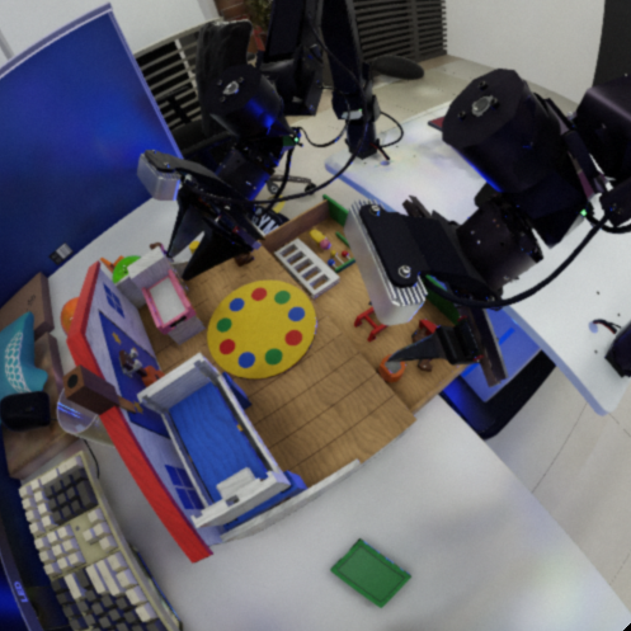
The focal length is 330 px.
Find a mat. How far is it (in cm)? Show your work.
Location: (254, 345)
Edge pixels: (208, 330), (316, 330)
Size in pixels = 316 - 208 = 108 px
Real size ≈ 13.0 cm
Distance = focal length × real size / size in pixels = 330 × 13.0 / 108 = 39.7 cm
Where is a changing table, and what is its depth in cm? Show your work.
Location: (172, 301)
Edge pixels: (149, 311), (185, 292)
Size in pixels = √((185 - 149)² + (311 - 292)²) = 41 px
Real size ≈ 4.9 cm
Distance = focal length × real size / size in pixels = 330 × 4.9 / 41 = 39.4 cm
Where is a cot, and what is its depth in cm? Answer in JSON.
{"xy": [224, 453], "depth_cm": 23.7}
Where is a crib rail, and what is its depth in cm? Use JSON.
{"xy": [315, 262], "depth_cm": 46.9}
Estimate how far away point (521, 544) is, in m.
0.218
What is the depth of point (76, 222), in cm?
64.3
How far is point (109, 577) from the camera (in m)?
0.260
